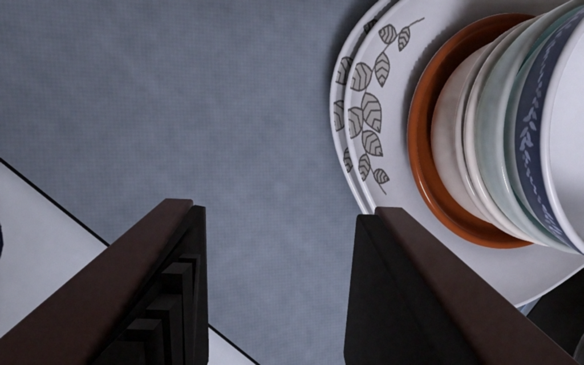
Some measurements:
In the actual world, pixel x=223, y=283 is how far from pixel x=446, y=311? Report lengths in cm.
About 22.1 centimeters

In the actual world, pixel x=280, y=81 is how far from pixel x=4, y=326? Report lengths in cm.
About 20.3 centimeters

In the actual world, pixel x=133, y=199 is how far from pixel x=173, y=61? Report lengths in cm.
About 8.0 centimeters

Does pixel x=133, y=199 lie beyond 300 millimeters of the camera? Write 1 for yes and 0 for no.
0

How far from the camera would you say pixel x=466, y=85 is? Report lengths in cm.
About 19.6 centimeters

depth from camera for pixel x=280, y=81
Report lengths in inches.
About 9.4 inches

